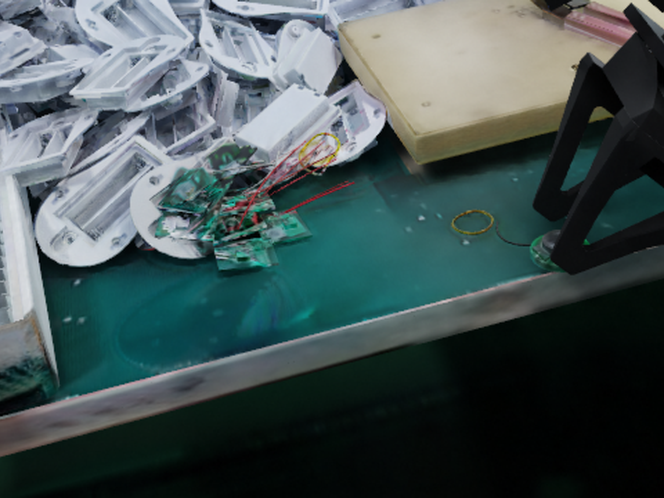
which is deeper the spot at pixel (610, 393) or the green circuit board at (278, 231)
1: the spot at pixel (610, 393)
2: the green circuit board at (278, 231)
1
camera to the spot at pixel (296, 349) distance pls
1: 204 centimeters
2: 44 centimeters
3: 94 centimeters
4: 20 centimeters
2
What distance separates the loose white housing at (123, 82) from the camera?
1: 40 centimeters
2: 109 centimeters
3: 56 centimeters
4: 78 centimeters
3
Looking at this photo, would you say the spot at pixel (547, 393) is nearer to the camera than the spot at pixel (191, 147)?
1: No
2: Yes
1
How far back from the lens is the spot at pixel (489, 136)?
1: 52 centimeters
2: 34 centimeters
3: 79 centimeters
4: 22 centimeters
1
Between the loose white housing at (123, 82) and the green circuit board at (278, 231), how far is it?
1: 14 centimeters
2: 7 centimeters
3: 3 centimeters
1
